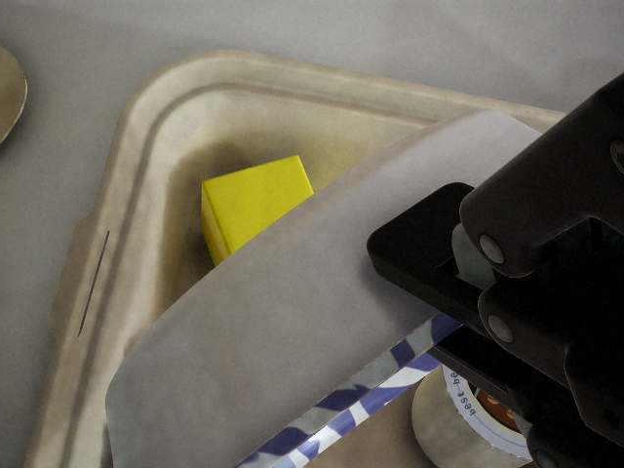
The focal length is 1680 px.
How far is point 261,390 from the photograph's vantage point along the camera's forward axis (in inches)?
11.38

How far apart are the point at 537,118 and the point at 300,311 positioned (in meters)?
0.212

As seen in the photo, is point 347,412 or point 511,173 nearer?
point 511,173

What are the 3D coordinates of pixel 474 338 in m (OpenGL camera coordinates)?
(0.027, -0.017, -0.278)

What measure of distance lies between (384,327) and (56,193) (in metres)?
0.251

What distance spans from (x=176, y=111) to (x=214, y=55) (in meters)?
0.020

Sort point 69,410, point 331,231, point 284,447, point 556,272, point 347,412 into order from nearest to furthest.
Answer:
point 556,272 < point 284,447 < point 331,231 < point 347,412 < point 69,410

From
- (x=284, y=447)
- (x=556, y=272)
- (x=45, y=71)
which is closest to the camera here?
(x=556, y=272)

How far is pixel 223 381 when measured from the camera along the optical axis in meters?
0.294

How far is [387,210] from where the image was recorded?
0.977 ft

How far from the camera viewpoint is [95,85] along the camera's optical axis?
1.758ft

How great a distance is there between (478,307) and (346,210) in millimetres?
51

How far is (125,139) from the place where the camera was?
47.2 centimetres

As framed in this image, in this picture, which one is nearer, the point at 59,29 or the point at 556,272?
the point at 556,272

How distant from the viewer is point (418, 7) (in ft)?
1.828

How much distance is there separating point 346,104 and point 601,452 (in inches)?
9.99

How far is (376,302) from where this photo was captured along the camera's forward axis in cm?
28.7

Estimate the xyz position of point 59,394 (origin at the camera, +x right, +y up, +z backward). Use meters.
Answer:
(-0.066, -0.042, -0.439)

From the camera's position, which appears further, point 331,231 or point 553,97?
point 553,97

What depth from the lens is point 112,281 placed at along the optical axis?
1.507 feet

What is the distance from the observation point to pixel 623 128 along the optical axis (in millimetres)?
188

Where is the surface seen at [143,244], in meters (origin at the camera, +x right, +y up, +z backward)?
(-0.047, -0.003, -0.474)

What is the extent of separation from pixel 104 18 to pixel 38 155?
5.5 cm
